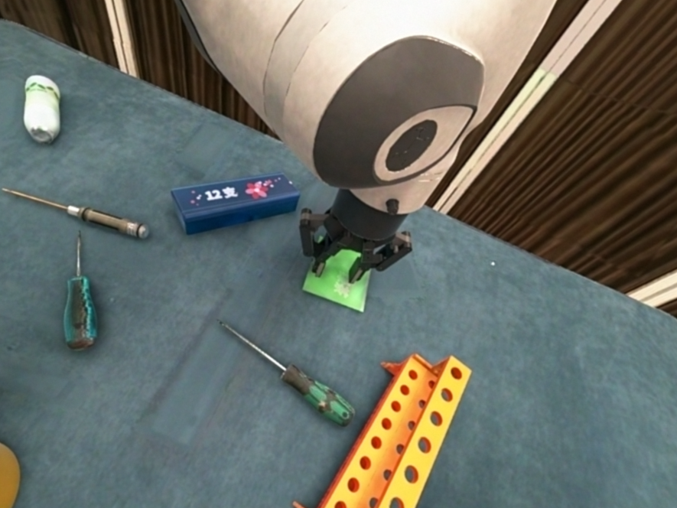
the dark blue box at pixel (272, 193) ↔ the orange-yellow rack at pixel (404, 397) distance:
12.2 inches
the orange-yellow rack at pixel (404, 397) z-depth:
12.6 inches
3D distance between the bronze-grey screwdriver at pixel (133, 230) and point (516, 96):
32.5 inches
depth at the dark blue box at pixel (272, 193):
17.9 inches
